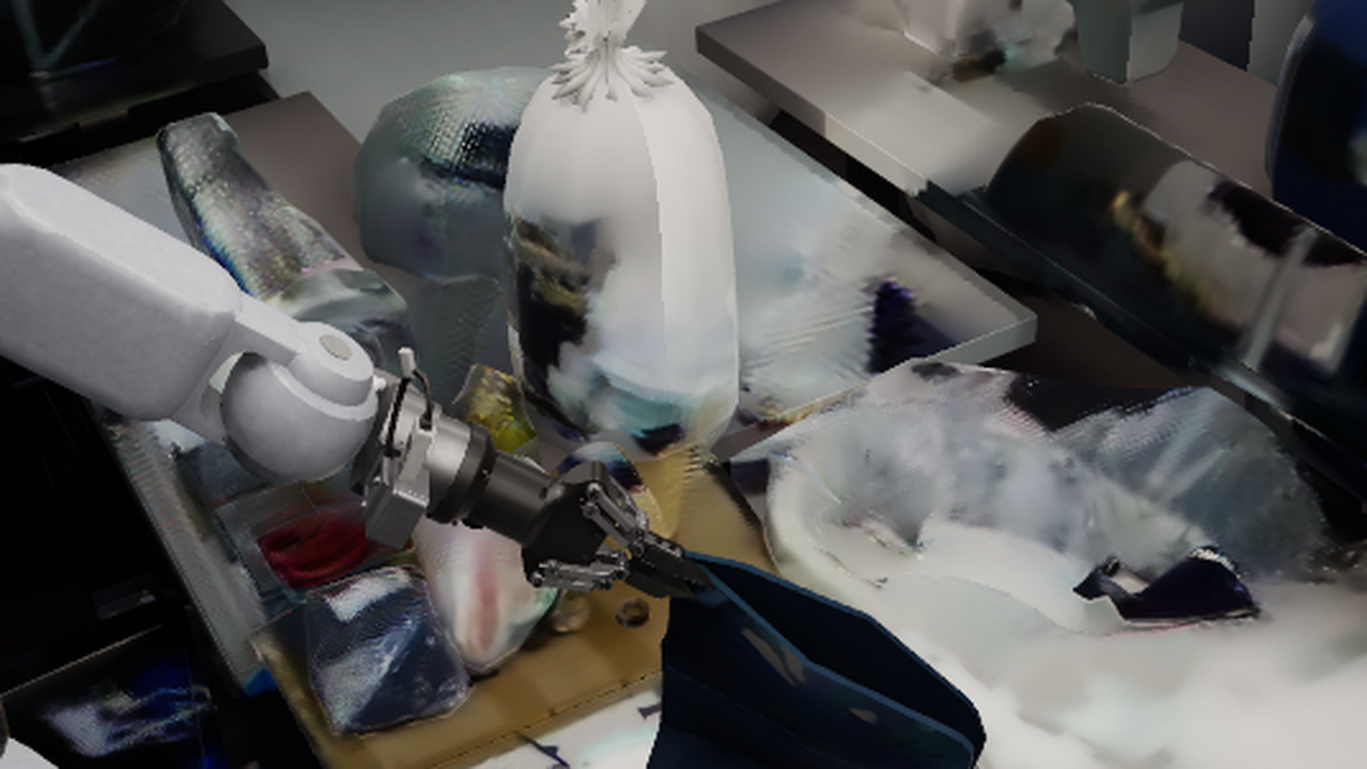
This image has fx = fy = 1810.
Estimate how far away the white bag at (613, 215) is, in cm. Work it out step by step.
Physical span ≈ 23.4 cm
Edges: (503, 223), (730, 208)
Apparent span = √((730 − 503)² + (223 − 208)²) = 227 px
Depth = focal length × physical span ÷ apparent span = 1810 × 23.4 ÷ 227 = 186.6 cm
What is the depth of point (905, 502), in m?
1.81
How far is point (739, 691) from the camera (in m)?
1.25
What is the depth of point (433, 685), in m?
1.57
